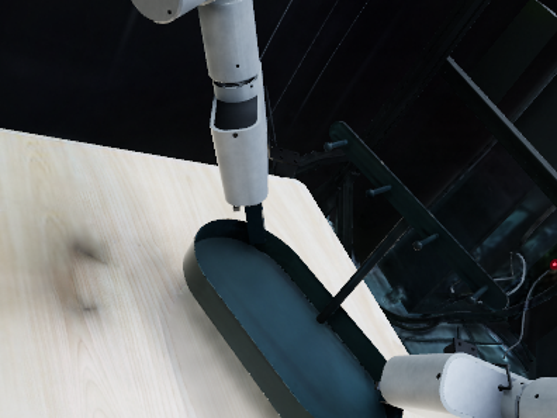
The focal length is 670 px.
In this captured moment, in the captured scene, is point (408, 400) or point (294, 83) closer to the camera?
point (408, 400)

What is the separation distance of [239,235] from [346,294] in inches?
5.89

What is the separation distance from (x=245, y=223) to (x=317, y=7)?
48.68 inches

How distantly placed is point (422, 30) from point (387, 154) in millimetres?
397

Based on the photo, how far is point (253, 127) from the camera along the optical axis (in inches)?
24.45

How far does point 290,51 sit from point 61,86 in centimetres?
65.0

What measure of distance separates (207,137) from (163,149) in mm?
142

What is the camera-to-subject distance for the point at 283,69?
1.96 m

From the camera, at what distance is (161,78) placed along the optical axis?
187.9cm

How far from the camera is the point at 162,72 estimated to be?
186.9 centimetres

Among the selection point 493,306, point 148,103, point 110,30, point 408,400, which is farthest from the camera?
point 148,103

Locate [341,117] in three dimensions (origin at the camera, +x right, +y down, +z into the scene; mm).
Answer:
(209, -306, 2261)

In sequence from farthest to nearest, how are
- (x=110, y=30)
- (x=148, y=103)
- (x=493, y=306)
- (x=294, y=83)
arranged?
1. (x=294, y=83)
2. (x=148, y=103)
3. (x=110, y=30)
4. (x=493, y=306)

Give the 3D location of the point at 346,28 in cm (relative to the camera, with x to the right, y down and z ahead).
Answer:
(20.1, -53.3, 201.0)

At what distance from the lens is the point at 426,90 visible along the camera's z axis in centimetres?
208.5

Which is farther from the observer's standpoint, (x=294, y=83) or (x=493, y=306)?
(x=294, y=83)

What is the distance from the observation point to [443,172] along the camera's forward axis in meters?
2.05

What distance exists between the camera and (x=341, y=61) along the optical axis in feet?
6.99

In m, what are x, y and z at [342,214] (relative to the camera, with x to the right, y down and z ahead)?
(0.191, 0.018, 2.011)

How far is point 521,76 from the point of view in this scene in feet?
6.19

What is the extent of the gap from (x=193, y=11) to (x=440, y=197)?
0.88 meters

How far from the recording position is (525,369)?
231.4cm

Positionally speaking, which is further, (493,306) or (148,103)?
(148,103)
